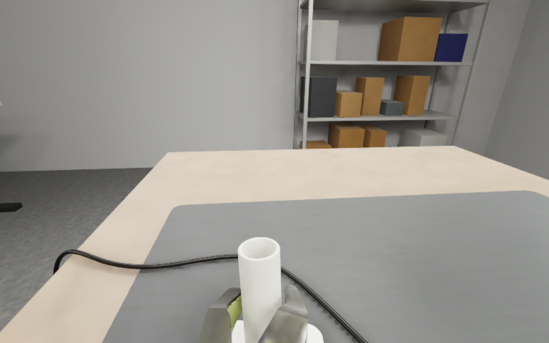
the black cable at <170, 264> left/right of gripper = left
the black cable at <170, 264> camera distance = 0.251 meters
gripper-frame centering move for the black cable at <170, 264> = left 0.097 meters and down 0.051 meters
